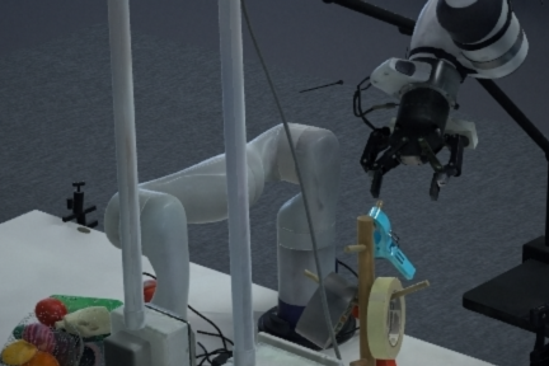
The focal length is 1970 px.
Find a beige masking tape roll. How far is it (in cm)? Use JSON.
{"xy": [386, 320], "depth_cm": 276.6}
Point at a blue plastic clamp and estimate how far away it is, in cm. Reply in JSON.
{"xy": [383, 240], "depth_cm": 281.4}
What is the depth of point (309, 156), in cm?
304.6
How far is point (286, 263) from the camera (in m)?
3.141
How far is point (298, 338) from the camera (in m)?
3.153
